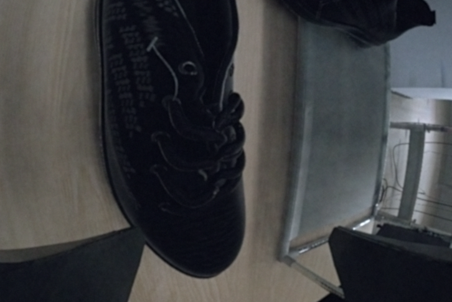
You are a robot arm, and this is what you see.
<question>Give the horizontal offset in the image from the fingertips to the black sneaker at (147, 11). (in m)</question>
<answer>0.041 left</answer>
<question>Still short of the black sneaker at (147, 11) after the jaws advance 0.1 m straight ahead? (Y/N)</question>
<answer>N.</answer>
<question>Is the surface at (77, 116) at a distance of less than 0.065 m from the tips of the gripper fingers? (Y/N)</question>
<answer>N.</answer>
